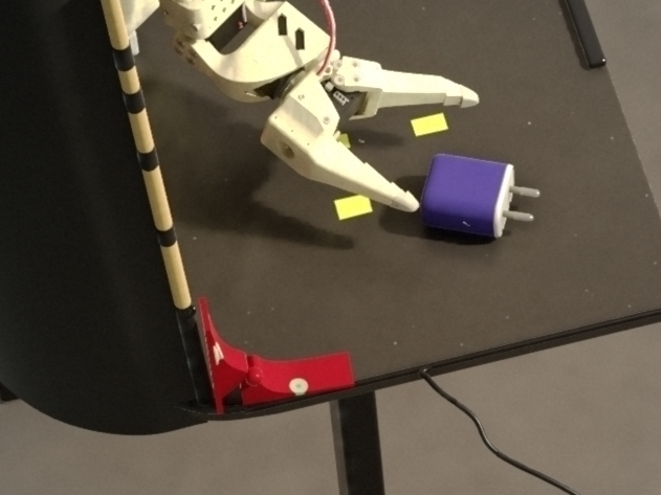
From where this photo was taken, how far away is pixel (629, 18), in feet? Answer: Approximately 11.9 feet
Could you check which is nearer to the camera, the cable @ (543, 477) or pixel (620, 381)? Answer: The cable @ (543, 477)
the camera and pixel (489, 477) more than 20 feet apart? (yes/no) Answer: No
How far back from the lens is pixel (152, 119), in feet? Answer: Approximately 8.9 feet
How far from the camera would you say pixel (79, 305) is, in feet? Answer: Approximately 8.2 feet
